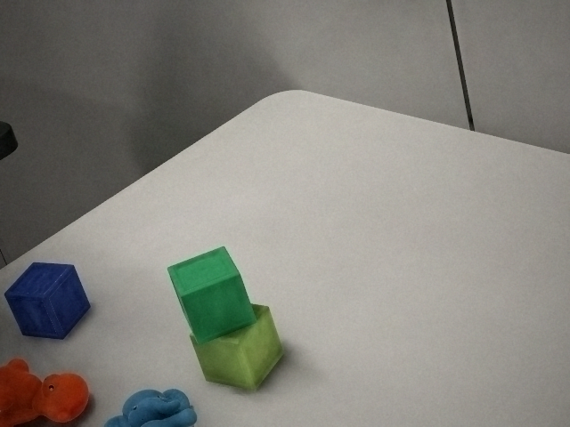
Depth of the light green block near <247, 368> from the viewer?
1.04 meters

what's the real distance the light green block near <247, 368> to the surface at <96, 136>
1.10 meters

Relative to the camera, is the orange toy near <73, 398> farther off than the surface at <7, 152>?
no

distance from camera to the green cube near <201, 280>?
1.02 meters

